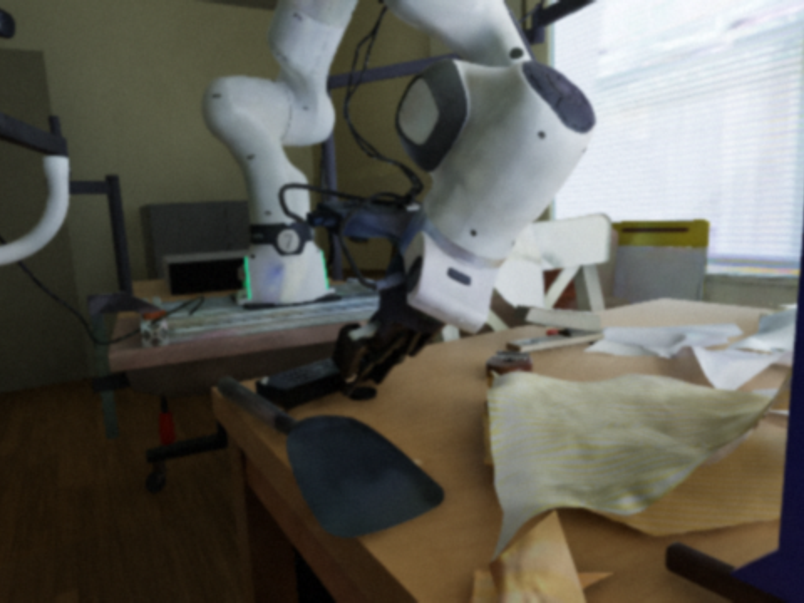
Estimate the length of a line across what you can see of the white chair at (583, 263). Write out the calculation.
True span ≈ 12.6 cm
Opposite edges: (542, 270), (607, 260)
Span in pixels = √((607 - 542)² + (270 - 260)²) = 66 px
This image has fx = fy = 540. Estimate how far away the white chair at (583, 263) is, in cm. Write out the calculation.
Depth = focal length × true span / span in pixels = 540 × 12.6 / 66 = 103.1 cm
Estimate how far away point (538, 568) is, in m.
0.246
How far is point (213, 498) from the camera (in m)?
1.896
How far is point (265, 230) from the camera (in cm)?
94.5
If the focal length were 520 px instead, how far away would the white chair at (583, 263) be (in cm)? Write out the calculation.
Depth = focal length × true span / span in pixels = 520 × 12.6 / 66 = 99.3 cm
